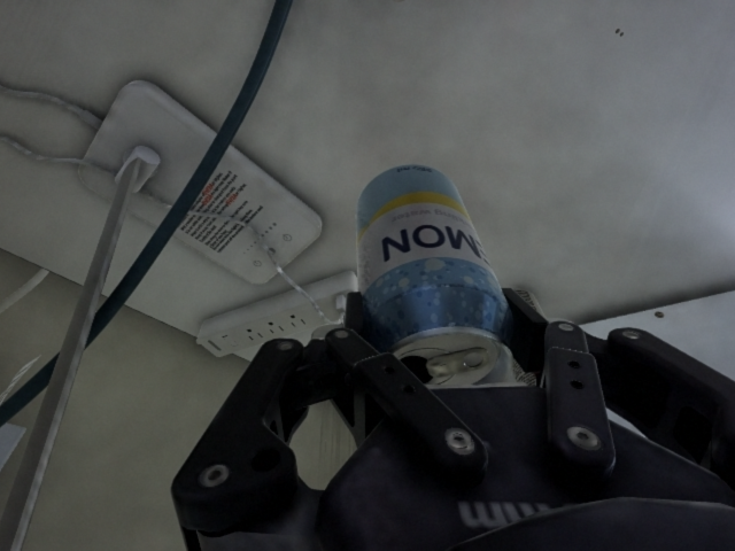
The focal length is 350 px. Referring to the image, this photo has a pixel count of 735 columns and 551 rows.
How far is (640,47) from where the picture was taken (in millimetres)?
259

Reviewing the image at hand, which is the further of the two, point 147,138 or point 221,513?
point 147,138

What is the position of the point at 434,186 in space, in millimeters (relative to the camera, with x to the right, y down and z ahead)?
(35, -46, 183)

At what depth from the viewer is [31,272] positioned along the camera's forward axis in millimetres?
368

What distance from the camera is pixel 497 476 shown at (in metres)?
0.071

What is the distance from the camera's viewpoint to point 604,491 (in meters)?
0.069

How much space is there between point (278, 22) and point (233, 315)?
1.005ft

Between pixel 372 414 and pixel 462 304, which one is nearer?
pixel 372 414

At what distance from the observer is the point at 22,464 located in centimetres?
14.5

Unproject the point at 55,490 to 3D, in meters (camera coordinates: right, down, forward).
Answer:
(-0.263, 0.181, 0.297)

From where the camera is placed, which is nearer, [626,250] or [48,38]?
[48,38]

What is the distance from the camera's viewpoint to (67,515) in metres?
0.294

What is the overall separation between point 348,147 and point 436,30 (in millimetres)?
104

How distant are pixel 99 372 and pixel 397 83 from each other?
0.400m

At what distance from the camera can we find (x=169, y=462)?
36.8 cm

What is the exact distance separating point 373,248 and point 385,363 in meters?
0.075

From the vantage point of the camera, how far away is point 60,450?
1.024 feet
